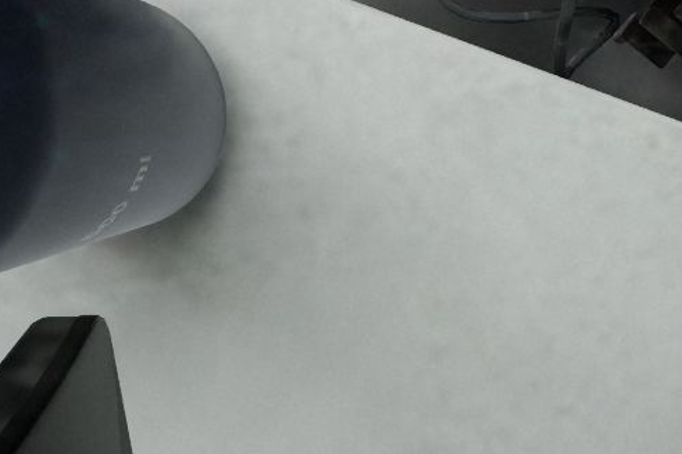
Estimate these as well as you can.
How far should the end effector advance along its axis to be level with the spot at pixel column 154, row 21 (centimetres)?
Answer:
about 20.0 cm
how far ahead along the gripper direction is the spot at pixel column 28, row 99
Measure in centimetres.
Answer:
about 8.1 cm
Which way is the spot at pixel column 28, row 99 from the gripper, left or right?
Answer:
left
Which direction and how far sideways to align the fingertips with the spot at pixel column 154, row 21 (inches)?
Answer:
3.1 in left
